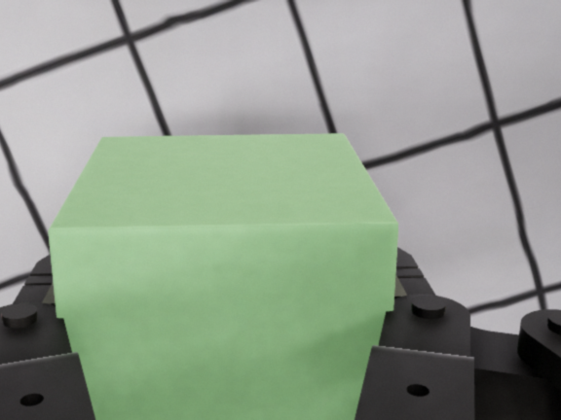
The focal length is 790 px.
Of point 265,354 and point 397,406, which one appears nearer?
point 397,406

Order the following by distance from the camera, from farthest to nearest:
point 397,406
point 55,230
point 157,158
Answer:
point 157,158
point 55,230
point 397,406

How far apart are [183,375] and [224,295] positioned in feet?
0.048

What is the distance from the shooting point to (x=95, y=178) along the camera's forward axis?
131mm

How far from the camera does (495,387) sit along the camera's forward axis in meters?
0.111

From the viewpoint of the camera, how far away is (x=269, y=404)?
0.120 metres

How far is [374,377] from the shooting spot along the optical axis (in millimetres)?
89

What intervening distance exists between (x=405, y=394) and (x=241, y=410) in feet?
0.134

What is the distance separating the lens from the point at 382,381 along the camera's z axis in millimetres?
89

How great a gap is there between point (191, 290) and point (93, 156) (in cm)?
4.3

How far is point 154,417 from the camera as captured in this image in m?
0.120

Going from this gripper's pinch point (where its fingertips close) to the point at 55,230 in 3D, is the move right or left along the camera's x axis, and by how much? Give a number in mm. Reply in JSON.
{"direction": "left", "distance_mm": 21}

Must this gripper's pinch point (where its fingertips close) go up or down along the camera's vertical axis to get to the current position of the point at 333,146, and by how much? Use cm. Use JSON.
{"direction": "up", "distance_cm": 2.6}

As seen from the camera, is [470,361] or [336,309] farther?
[336,309]

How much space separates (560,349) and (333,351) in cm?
3.2

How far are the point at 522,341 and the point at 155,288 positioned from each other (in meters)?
0.052

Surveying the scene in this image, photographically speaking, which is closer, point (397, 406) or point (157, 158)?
point (397, 406)

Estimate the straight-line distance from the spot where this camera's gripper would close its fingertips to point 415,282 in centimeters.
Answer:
3.8

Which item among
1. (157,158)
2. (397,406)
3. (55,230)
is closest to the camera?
(397,406)

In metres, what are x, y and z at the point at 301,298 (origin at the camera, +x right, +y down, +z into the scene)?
(0.003, 0.013, 0.115)

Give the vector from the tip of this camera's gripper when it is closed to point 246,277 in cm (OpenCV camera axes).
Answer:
(0.6, -0.4, -4.2)

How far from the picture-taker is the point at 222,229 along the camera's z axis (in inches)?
4.34

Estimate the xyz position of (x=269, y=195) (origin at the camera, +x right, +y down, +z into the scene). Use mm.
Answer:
(-2, -2, 123)

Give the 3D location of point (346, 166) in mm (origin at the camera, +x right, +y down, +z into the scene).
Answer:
(11, -8, 138)

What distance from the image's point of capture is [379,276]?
0.114m

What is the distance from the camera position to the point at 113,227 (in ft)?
0.359

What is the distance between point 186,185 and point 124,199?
0.012 m
